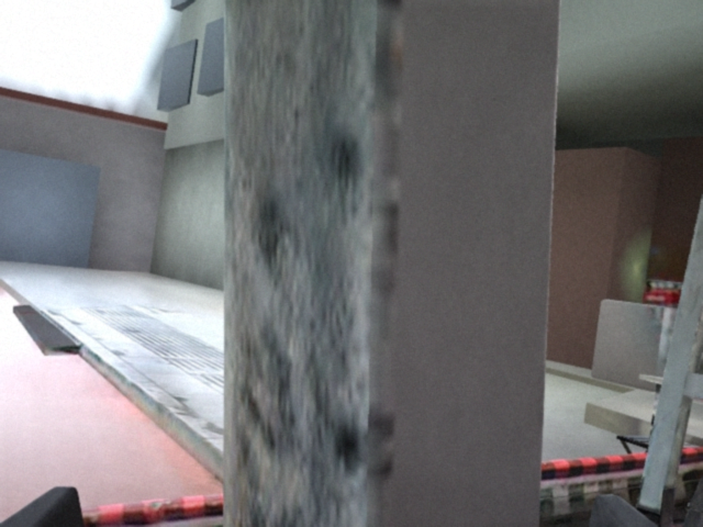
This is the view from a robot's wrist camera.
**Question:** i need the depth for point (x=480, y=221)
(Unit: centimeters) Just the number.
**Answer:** 8.0

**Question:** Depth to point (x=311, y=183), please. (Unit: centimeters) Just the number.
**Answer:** 7.8

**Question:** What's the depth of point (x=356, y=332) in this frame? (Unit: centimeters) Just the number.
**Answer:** 7.3

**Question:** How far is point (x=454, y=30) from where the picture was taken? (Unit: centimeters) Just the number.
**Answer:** 7.5

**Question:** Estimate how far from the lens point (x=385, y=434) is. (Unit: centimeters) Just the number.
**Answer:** 7.4

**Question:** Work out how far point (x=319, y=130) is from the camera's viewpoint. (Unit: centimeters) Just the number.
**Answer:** 7.6

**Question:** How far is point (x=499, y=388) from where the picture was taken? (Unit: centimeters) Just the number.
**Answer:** 8.5

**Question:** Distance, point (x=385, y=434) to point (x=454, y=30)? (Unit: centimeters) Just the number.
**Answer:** 4.1

